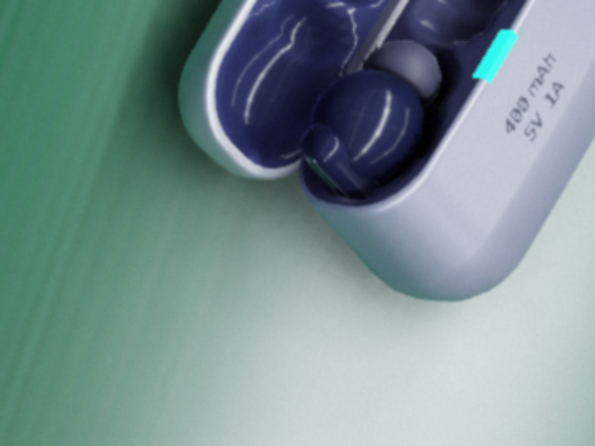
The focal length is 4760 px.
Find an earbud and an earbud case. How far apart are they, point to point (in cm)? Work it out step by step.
Earbud: pixel (380, 128), depth ≈ 66.1 cm
Earbud case: pixel (509, 100), depth ≈ 66.9 cm
Difference across the image ≈ 1.8 cm
Depth difference = 66.9 − 66.1 = 0.8 cm
Distance = √(difference across the image² + depth difference²) = √(1.8² + 0.8²) = 2.0 cm
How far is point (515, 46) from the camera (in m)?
0.670
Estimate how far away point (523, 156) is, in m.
0.672
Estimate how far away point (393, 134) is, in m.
0.662
